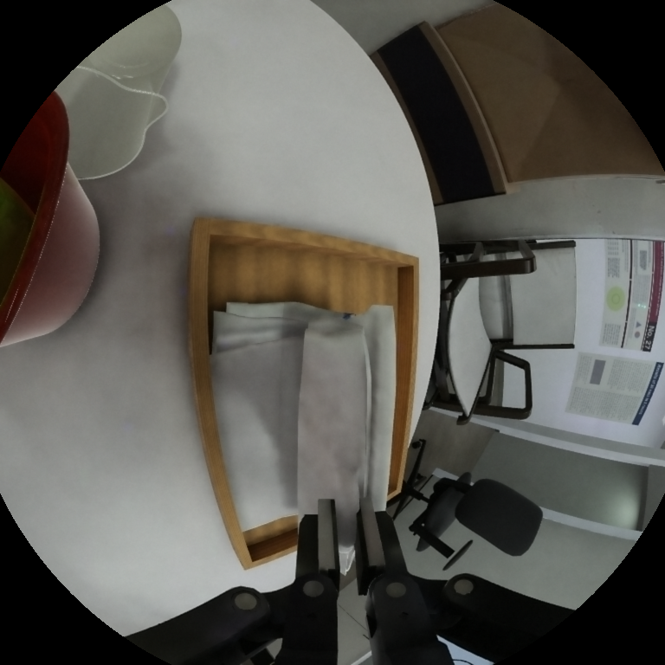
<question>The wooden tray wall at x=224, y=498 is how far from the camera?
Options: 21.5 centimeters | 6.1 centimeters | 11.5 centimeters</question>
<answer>11.5 centimeters</answer>
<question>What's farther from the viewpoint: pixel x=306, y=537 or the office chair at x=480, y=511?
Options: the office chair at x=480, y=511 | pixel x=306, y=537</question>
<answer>the office chair at x=480, y=511</answer>
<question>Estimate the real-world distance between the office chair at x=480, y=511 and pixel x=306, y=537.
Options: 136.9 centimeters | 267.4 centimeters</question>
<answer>136.9 centimeters</answer>
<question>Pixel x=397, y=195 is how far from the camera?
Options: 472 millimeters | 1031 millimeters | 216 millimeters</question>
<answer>216 millimeters</answer>
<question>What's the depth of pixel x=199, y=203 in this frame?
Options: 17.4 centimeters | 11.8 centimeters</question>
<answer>11.8 centimeters</answer>
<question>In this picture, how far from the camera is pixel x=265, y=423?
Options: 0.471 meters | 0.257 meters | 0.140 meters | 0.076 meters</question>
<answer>0.140 meters</answer>
